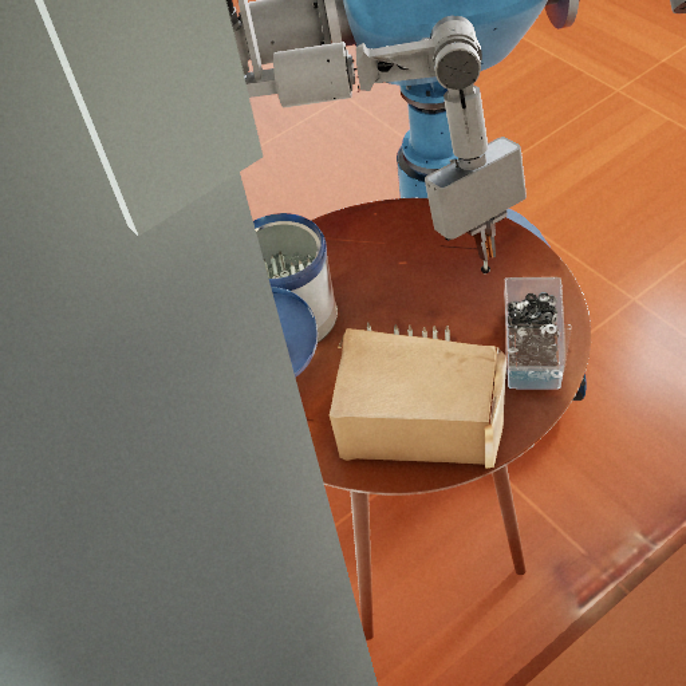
What's the distance from my viewpoint to the clear plastic washer box at (545,351)? I need it in feet. A rough figure will do.
The estimated depth of the clear plastic washer box at (545,351) from the camera is 4 feet.

What distance separates the brown cardboard box at (428,387) from the camera? I need it in feet. A rough figure will do.
From the lens, the brown cardboard box at (428,387) is about 4 feet away.

Tell me how far into the scene the surface at (458,81) sits, measured from the camera. I need it in feet. A rough figure will do.
In camera coordinates, the surface at (458,81) has a depth of 4 feet.

How far is the surface at (421,46) from where the picture was taken? I need it in feet. A rough figure will do.
In this image, the depth of the surface at (421,46) is roughly 4 feet.

